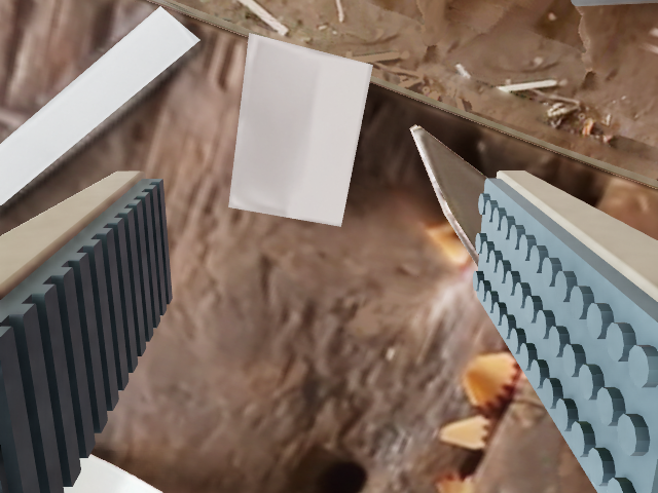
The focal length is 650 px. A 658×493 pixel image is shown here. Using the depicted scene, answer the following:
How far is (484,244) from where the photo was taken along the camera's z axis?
9.3cm

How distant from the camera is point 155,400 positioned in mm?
178

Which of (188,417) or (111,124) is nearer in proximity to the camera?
(111,124)

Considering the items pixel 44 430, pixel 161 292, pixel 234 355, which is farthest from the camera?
pixel 234 355

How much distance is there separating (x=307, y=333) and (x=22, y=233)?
11.2 centimetres

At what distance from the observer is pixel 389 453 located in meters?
0.186

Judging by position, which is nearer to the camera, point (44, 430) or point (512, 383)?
point (44, 430)

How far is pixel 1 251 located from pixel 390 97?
0.357 feet

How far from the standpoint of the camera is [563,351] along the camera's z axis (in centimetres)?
6.4

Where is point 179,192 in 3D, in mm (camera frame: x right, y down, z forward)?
(-37, -13, 160)

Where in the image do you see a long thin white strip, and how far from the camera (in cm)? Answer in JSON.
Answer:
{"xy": [152, 44], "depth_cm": 14.7}

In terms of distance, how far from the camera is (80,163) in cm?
15.7

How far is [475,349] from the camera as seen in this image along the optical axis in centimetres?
17.6

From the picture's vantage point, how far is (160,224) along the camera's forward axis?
95 mm

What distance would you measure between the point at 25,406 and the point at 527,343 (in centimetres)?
5.3

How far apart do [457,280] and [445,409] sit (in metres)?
0.038

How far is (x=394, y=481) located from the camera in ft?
0.619

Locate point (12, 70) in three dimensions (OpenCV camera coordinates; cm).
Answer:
(-7.2, -4.0, 15.0)
